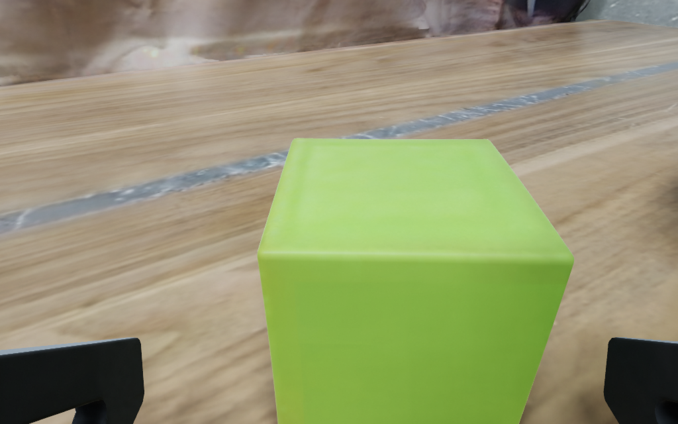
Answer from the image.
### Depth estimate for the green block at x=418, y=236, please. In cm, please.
7.7 centimeters.

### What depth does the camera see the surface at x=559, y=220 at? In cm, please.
Roughly 18.3 centimeters.

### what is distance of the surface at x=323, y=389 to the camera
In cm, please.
9.1 centimeters.

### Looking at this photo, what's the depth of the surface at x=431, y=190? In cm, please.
Roughly 9.2 centimeters.

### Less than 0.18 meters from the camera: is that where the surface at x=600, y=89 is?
No.

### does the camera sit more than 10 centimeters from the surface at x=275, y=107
Yes.

